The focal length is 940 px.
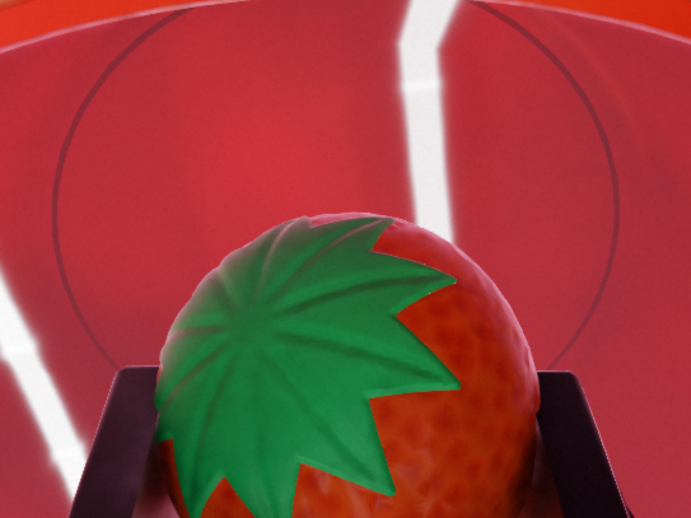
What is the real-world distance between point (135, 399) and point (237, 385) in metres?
0.016

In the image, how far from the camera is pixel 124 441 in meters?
0.092

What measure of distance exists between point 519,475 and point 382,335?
2.1cm

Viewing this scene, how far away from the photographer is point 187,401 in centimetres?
9.0

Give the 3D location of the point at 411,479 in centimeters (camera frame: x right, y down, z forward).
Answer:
(0.6, 2.0, 8.3)

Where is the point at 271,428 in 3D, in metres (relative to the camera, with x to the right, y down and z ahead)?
(-0.007, 0.015, 0.084)

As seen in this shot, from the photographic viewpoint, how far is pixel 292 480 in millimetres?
83

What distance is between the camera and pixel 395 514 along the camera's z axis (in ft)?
0.274

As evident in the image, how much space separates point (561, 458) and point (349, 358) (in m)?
0.024

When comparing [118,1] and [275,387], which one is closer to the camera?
[118,1]

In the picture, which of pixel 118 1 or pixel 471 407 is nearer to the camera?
pixel 118 1

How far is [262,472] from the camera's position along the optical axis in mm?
84

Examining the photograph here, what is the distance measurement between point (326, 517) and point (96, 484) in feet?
0.072

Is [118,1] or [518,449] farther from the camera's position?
[518,449]

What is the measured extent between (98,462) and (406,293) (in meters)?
0.034

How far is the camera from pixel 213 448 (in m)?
0.087

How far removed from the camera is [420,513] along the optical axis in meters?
0.084

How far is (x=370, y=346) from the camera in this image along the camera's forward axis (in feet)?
0.278

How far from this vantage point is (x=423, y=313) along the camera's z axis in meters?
0.087

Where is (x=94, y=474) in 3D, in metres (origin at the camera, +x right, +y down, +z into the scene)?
(-0.024, 0.020, 0.088)
